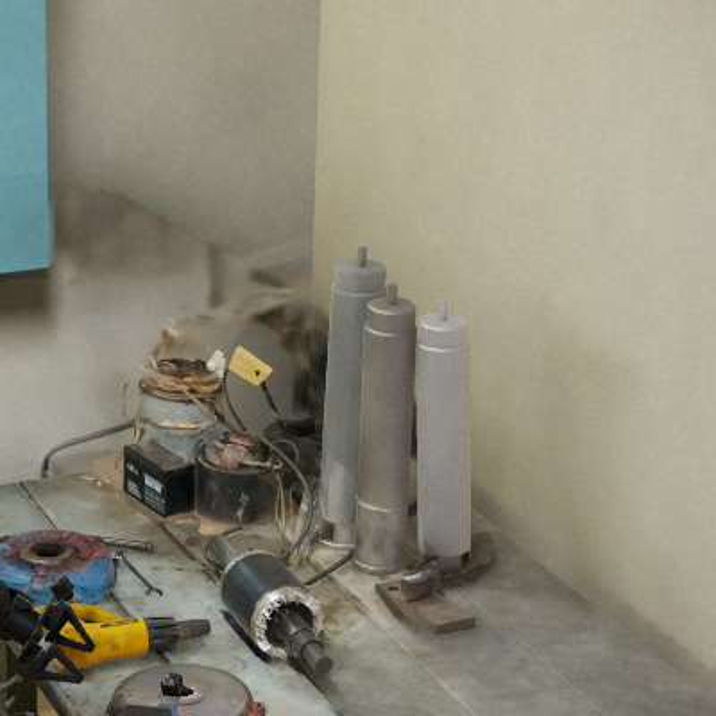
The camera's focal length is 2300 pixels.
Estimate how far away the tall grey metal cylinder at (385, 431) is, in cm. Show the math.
Actual size ~ 52.3 cm
Opposite edges: (379, 574), (392, 283)
Size in pixels = sqrt((392 - 379)**2 + (574 - 283)**2) = 291 px
Depth = focal length * actual size / size in pixels = 2300 * 52.3 / 291 = 413.4 cm
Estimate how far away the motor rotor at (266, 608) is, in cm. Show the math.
Actual size ~ 12.0 cm
Opposite edges: (243, 629), (299, 580)
Size in pixels = sqrt((299 - 243)**2 + (629 - 580)**2) = 74 px
Depth = focal length * actual size / size in pixels = 2300 * 12.0 / 74 = 373.0 cm
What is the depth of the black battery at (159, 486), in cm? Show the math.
Actual size ~ 13.8 cm
Opposite edges: (159, 443), (159, 513)
Size in pixels = 513 - 443 = 70 px
Depth = focal length * actual size / size in pixels = 2300 * 13.8 / 70 = 453.4 cm
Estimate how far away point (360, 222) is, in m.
4.86
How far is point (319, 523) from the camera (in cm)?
413.6
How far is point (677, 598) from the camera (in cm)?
389.6
